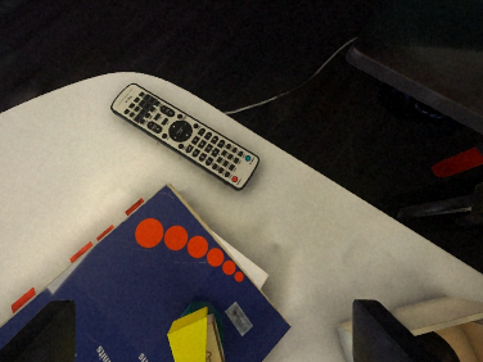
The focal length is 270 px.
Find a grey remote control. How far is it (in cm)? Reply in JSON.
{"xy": [235, 171], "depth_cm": 32.7}
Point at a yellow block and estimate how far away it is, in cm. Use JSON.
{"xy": [189, 351], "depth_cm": 16.2}
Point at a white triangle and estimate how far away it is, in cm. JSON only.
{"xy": [245, 262], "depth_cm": 27.3}
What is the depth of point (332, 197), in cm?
33.8
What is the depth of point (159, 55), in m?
1.336
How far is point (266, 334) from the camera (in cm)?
24.9
